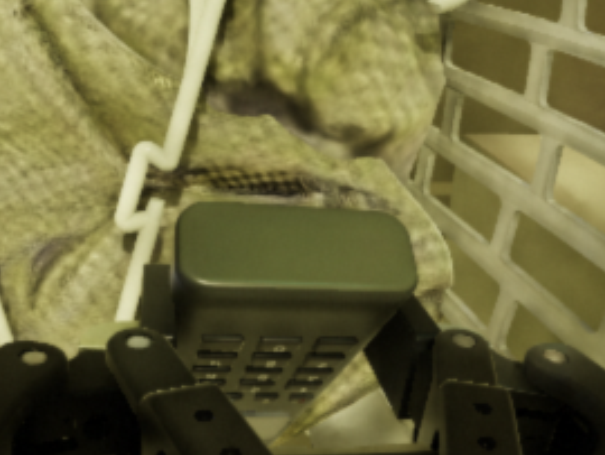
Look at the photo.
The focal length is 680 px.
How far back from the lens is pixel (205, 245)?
Roughly 0.132 meters.
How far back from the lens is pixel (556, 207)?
Roughly 0.247 meters.
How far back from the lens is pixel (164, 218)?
Roughly 0.304 meters.
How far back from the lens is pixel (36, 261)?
Roughly 0.291 meters.
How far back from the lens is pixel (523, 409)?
Roughly 0.130 meters.
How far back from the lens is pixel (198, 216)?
Roughly 0.136 meters.
